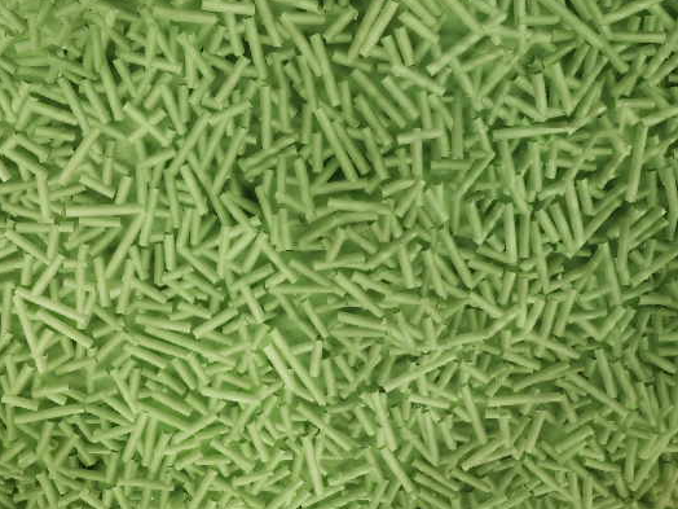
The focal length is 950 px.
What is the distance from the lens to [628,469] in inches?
7.26

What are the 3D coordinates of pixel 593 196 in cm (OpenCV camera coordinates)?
(4.4, -1.0, 17.0)

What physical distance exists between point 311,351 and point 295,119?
40mm

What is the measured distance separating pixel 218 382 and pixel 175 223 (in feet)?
0.095

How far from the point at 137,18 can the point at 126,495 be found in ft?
0.277

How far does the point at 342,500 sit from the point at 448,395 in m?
0.028

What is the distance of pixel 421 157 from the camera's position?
0.157m

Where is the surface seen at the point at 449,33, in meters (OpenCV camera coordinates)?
(0.017, -0.035, 0.156)

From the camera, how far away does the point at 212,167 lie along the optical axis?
0.163m

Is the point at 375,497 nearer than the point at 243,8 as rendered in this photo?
No

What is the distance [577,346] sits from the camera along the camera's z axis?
0.174 metres

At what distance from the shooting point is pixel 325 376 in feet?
0.544

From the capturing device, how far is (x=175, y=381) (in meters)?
0.165

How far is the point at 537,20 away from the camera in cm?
15.5

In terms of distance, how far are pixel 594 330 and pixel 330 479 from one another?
55 mm

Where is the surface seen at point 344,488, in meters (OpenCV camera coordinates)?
(0.001, 0.044, 0.178)

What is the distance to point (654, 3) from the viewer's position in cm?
15.9

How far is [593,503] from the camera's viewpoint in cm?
18.7
